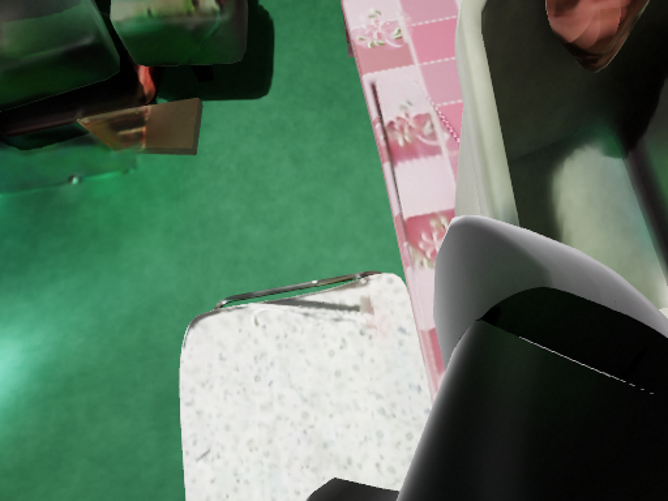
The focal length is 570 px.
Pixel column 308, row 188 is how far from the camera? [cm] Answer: 157 cm
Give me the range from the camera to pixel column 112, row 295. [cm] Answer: 153 cm
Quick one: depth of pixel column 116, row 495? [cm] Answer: 134 cm
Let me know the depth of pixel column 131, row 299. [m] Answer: 1.52 m
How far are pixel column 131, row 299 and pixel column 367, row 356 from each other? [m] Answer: 1.00 m
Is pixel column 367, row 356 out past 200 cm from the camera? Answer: no
